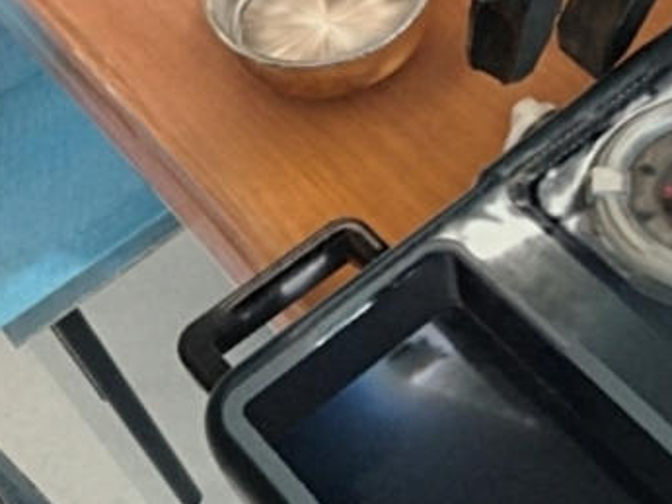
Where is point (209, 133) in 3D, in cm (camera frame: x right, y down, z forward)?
(-5.3, -5.0, 53.4)

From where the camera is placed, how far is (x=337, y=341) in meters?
0.425

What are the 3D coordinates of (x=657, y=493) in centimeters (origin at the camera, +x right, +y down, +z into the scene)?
(10.4, 7.8, 40.4)

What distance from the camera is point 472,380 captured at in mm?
438

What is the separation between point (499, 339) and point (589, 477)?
60 millimetres

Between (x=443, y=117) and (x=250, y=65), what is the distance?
83 mm

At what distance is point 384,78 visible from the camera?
21.07 inches

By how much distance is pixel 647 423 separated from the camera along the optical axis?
0.385 meters

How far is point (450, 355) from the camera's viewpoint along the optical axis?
0.445 metres

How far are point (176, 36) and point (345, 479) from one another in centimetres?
23.5

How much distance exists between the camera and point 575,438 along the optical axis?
1.377ft

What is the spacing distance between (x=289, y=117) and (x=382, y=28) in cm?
5.9

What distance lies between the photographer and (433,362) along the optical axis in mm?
444

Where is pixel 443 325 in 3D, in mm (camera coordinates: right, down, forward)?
(38, 27, 452)

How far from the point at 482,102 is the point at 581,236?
0.358 feet

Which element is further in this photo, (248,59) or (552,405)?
(248,59)

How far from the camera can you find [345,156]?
516mm

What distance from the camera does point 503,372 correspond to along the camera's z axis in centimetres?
43.8

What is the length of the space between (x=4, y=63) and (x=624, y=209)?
1.711ft
